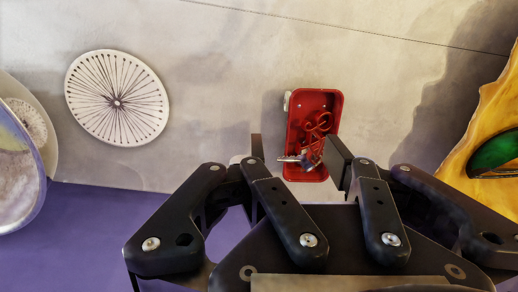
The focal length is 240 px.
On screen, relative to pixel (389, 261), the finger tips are higher.
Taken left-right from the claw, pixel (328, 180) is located 2.7 inches right.
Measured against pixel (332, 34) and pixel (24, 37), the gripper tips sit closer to pixel (332, 34).
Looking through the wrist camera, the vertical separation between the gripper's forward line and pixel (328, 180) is 4.0 inches down.
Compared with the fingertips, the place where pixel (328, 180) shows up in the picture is lower.
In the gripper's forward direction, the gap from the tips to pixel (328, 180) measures 4.1 inches.
